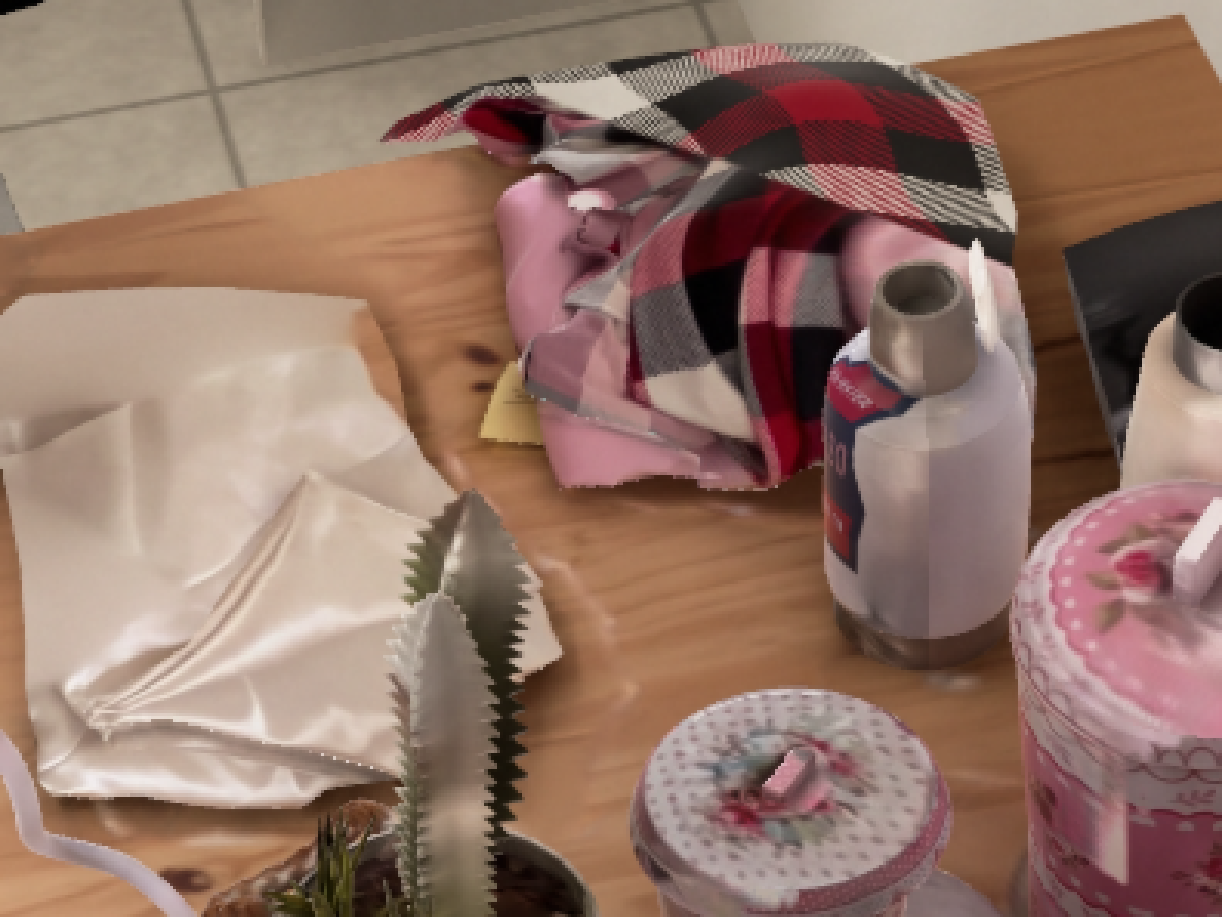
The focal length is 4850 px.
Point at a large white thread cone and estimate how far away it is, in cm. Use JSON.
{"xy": [911, 554], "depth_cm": 195.5}
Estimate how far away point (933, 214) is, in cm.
211.2
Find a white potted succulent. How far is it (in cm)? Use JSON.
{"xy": [464, 813], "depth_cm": 169.0}
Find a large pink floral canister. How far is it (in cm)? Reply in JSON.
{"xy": [1124, 578], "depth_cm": 178.8}
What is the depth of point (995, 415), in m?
1.932
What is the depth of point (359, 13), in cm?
351.6
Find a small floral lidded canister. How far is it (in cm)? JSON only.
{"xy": [714, 785], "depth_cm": 178.8}
